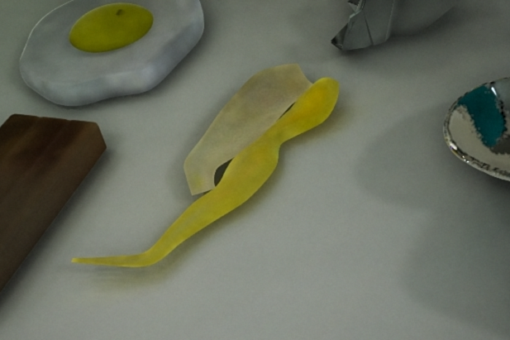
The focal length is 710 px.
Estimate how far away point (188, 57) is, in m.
0.244
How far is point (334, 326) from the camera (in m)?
0.156
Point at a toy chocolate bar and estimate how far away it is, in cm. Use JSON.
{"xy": [6, 213], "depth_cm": 18.7}
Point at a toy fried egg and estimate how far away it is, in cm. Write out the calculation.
Pixel: (84, 68)
Endpoints: (22, 52), (187, 52)
Apparent size = 187 - 22 = 165 px
True size ~ 5.9 cm
Distance from the camera = focal length * true size / apparent size = 710 * 5.9 / 165 = 25.4 cm
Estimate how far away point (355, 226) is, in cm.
17.6
